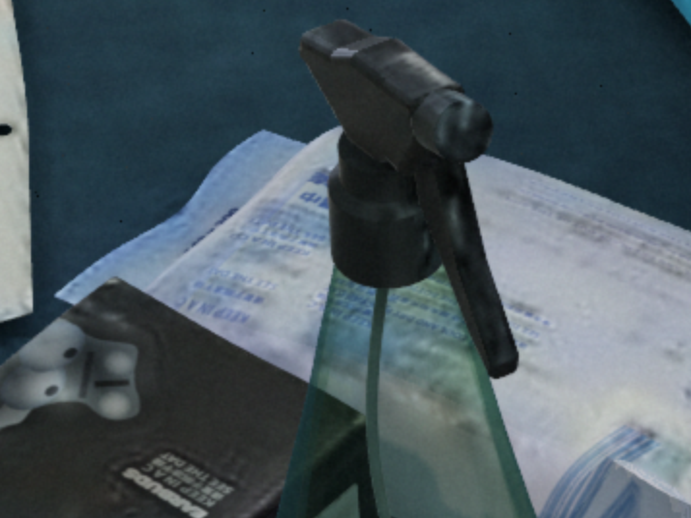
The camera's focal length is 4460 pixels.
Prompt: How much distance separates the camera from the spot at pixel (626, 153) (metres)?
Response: 1.52

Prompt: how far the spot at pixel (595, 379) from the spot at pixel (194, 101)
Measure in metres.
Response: 0.28

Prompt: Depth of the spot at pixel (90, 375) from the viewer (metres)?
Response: 1.34

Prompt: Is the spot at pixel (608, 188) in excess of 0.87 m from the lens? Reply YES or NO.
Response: YES.

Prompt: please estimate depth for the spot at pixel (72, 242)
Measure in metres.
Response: 1.50

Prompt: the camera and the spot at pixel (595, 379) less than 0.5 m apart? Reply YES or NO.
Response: NO.

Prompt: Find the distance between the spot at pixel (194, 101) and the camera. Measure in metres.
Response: 1.55

